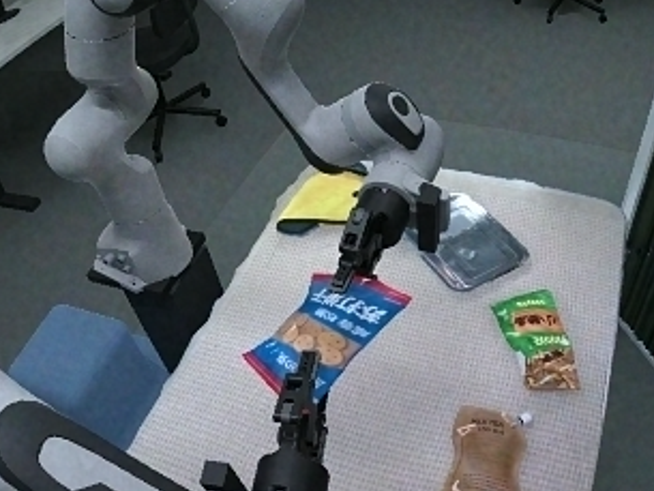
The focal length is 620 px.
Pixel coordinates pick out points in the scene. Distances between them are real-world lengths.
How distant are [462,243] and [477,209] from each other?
0.091 meters

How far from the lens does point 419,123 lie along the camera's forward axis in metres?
0.859

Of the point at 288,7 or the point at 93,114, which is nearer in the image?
the point at 288,7

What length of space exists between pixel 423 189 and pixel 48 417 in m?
0.559

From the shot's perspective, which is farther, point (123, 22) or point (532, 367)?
point (532, 367)

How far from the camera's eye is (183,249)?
1.205 m

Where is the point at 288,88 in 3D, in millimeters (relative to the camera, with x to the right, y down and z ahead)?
(-58, -224, 875)

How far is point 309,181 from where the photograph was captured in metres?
1.342

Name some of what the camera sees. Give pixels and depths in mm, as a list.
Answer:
- green snack bag (539, 356): 925 mm
- brown drink pouch (489, 459): 813 mm

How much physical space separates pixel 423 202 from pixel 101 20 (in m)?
0.523

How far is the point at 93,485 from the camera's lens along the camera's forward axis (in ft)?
1.176

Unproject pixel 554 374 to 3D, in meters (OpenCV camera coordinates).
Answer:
(0.352, 0.198, 0.903)

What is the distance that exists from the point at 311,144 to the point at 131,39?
1.068ft

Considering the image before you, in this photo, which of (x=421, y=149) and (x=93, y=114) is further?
(x=93, y=114)

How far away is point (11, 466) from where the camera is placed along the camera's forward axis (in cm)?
33.9

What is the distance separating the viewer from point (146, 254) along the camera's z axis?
3.766 feet

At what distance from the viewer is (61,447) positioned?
0.362m

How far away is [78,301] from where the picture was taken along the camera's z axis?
2292 millimetres
